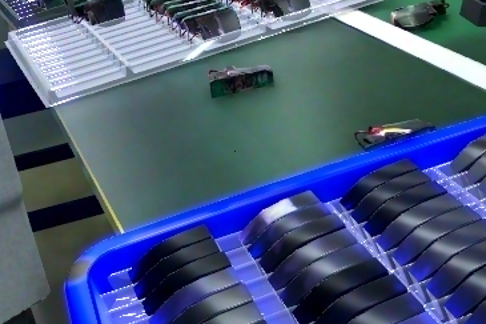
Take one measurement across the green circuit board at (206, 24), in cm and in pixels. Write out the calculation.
Real size ≈ 7.4 cm
Opposite edges: (186, 31), (236, 16)
Apparent size = √((236 − 186)² + (31 − 16)²) = 52 px
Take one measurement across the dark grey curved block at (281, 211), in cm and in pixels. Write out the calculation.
Real size ≈ 6.7 cm
Opposite edges: (238, 238), (312, 193)
Apparent size = √((312 − 238)² + (238 − 193)²) = 87 px
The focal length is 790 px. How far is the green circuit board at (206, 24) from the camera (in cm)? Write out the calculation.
Depth = focal length × real size / apparent size = 790 × 7.4 / 52 = 112.4 cm
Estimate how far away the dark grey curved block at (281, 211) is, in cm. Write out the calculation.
Depth = focal length × real size / apparent size = 790 × 6.7 / 87 = 60.8 cm
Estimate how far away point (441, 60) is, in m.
0.91
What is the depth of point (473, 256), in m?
0.52
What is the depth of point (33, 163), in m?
2.23
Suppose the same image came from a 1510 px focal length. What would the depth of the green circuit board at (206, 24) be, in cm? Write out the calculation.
Depth = focal length × real size / apparent size = 1510 × 7.4 / 52 = 214.9 cm
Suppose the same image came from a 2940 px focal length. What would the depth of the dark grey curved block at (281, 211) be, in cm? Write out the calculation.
Depth = focal length × real size / apparent size = 2940 × 6.7 / 87 = 226.4 cm
